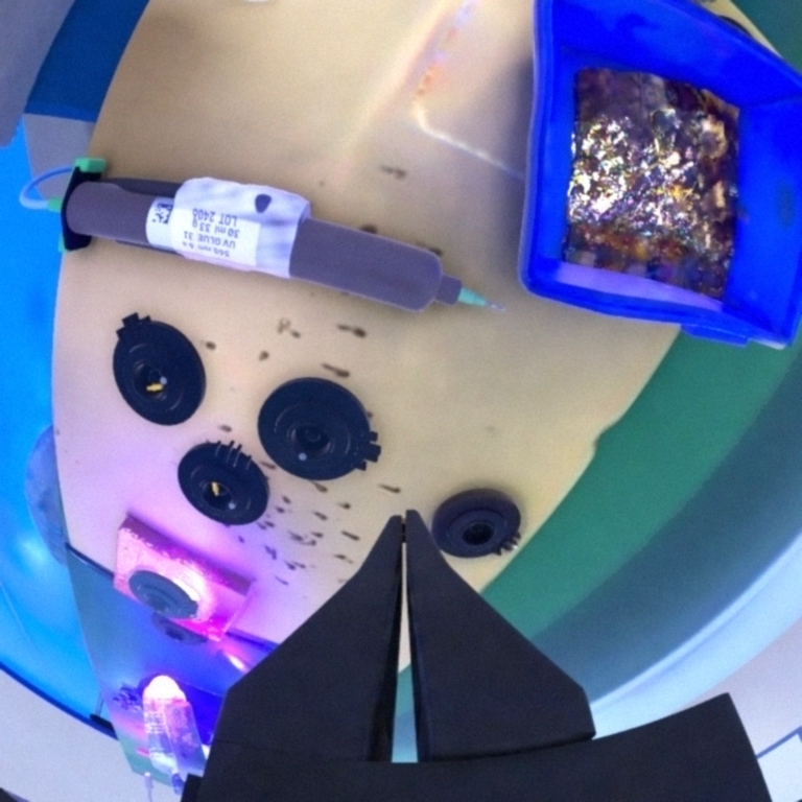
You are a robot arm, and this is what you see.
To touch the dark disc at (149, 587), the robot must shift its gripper 17.8 centimetres to the left, 13.2 centimetres down and 5.5 centimetres forward.
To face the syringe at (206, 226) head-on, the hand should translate 7.1 centimetres to the left and 8.6 centimetres up.
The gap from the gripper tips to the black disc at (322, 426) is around 7.5 centimetres.
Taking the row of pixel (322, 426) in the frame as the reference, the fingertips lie below it.
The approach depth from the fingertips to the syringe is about 5.0 centimetres.
